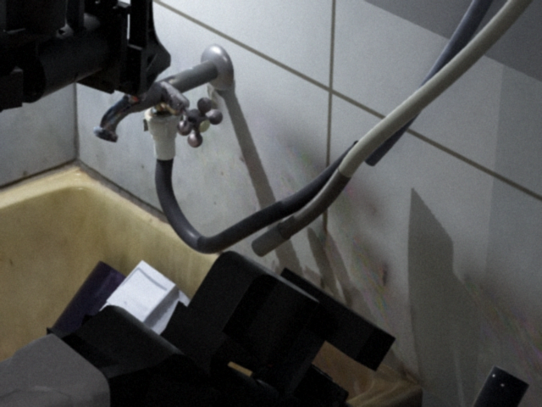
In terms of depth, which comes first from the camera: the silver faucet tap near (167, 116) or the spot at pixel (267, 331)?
The spot at pixel (267, 331)
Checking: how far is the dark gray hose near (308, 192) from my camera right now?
Approximately 1.79m
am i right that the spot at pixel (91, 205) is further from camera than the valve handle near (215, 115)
Yes
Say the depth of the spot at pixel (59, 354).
Approximately 1.06m
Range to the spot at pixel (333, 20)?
Approximately 1.76m
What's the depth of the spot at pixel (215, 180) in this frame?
Approximately 2.01m
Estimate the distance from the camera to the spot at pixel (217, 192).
Approximately 2.01m
